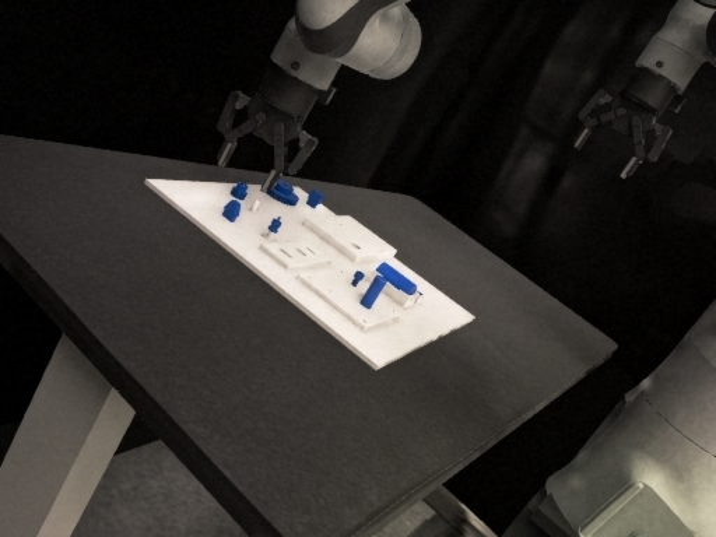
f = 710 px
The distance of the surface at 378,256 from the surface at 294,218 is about 143 mm.
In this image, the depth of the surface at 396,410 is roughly 723 mm.
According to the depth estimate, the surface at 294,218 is 1073 mm from the camera.
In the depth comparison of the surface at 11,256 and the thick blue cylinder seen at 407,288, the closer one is the surface at 11,256.
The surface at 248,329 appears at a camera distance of 707 mm.
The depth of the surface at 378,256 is 1105 mm.
